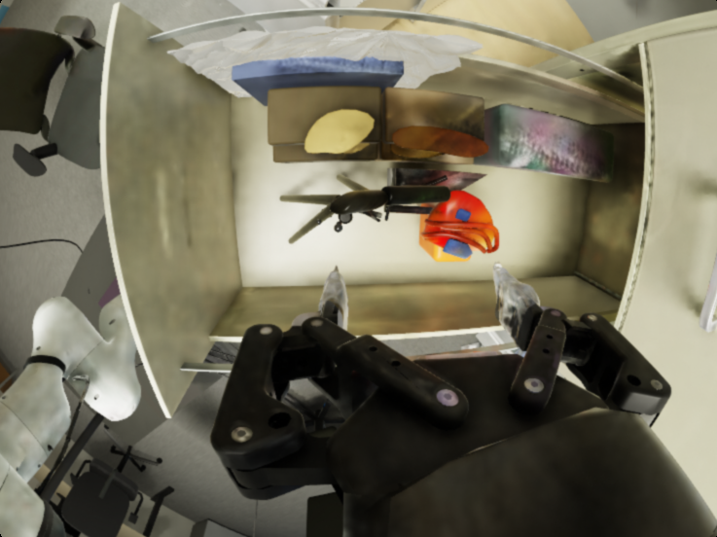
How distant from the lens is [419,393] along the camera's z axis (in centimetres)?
7.0

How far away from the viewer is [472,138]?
318mm

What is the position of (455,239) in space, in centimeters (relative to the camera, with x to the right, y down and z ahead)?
(11.8, -3.5, 35.9)

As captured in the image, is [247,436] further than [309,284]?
No

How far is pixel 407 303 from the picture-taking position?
0.43 metres

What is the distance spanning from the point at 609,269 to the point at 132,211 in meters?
0.68

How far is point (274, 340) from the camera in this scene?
101 mm

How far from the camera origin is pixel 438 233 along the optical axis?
349mm

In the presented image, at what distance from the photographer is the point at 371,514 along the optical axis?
4.0 cm

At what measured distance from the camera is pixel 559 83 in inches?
10.57

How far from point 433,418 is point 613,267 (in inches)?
22.33

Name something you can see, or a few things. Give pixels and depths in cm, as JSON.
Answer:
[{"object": "dark patterned case", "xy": [574, 147], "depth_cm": 33.7}, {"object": "clear bag", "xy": [333, 60], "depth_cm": 25.6}, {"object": "small black tripod", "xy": [418, 195], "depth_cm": 26.3}]

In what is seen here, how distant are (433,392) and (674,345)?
0.25 metres

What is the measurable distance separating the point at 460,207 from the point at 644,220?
201mm

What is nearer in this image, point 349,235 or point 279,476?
point 279,476

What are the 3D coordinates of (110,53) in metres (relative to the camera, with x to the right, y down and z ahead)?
(-0.173, -0.149, 0.126)

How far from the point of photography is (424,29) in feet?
1.61

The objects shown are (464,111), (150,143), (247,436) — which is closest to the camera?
(247,436)
